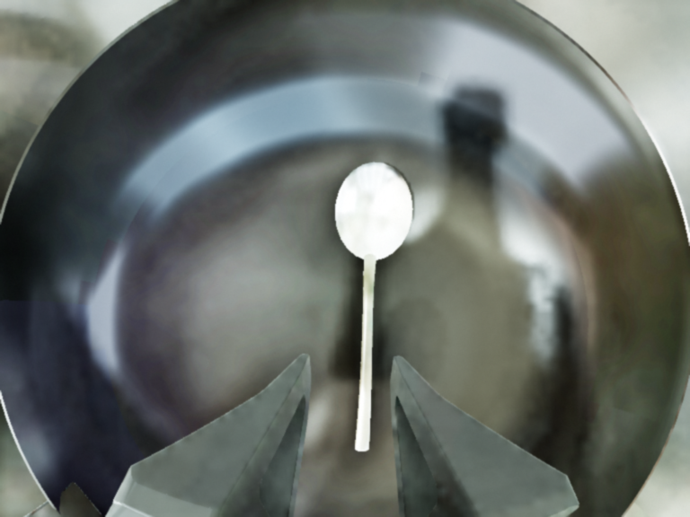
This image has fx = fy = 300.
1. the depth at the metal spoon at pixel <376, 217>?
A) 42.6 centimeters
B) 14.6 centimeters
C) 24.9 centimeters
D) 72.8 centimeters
B) 14.6 centimeters
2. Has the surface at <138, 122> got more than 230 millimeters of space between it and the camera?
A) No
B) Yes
A) No
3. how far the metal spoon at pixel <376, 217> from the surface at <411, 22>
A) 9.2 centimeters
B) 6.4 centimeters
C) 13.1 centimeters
A) 9.2 centimeters
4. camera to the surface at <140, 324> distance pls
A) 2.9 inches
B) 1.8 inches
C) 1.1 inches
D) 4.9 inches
D) 4.9 inches
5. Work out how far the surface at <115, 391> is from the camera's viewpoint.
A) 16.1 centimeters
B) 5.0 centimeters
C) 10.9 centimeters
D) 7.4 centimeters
C) 10.9 centimeters
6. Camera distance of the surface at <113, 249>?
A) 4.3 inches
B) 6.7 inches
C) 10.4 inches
A) 4.3 inches
